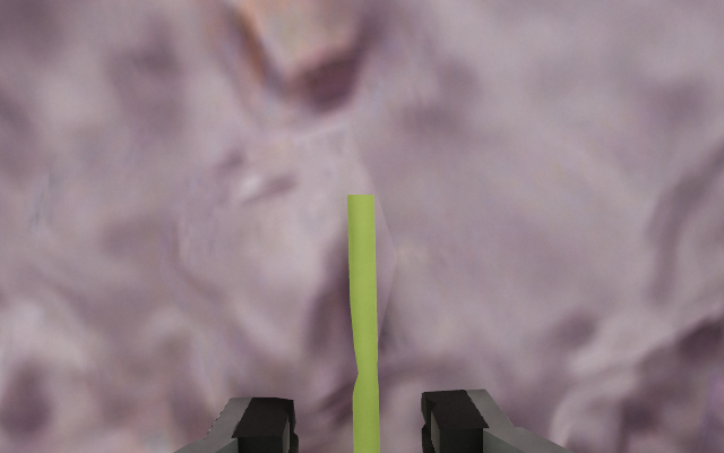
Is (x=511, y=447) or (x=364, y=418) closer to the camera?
(x=511, y=447)

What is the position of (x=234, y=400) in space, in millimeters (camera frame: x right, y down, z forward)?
(-28, 38, 77)

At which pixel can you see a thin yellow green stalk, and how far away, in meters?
(361, 245), 0.079 meters

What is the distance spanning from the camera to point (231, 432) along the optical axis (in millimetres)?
66

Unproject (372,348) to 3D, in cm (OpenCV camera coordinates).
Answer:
(0.2, 2.8, 8.1)

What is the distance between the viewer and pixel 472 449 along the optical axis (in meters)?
0.066

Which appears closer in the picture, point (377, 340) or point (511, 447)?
point (511, 447)

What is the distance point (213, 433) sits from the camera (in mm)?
66

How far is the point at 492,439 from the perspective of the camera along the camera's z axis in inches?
2.50

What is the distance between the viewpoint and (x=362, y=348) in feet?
0.263

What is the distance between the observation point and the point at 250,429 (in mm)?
67

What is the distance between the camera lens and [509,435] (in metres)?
0.063

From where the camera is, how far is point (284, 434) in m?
0.067

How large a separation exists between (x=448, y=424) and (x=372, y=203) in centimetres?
4.7

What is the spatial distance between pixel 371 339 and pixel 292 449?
0.095 ft

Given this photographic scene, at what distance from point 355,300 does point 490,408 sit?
0.036 metres
